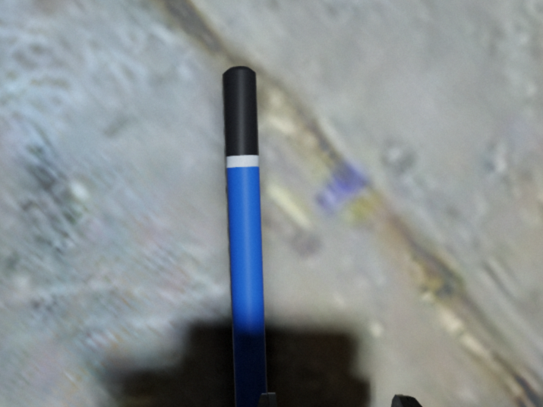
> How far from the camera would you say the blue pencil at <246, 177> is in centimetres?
13 cm
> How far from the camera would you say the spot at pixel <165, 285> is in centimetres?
14 cm
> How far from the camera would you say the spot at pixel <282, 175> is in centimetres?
14 cm
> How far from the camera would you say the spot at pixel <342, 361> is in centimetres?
14 cm
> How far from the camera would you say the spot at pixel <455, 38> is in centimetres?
14 cm
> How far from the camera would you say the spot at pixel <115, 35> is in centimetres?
14 cm
